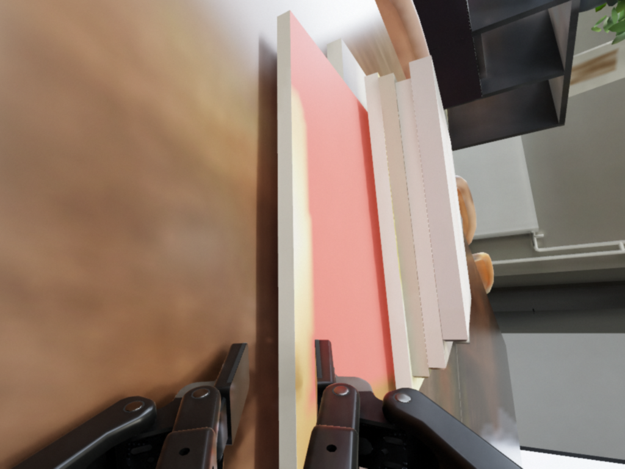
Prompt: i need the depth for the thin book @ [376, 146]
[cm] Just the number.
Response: 28.1

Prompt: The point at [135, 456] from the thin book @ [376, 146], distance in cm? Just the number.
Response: 24.7

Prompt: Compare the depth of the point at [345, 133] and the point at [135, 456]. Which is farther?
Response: point at [345, 133]

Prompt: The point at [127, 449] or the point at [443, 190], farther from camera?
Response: point at [443, 190]

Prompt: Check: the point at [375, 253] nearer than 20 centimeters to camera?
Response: No.

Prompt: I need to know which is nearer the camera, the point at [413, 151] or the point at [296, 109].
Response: point at [296, 109]

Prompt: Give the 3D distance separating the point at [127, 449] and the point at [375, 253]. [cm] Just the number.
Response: 21.2

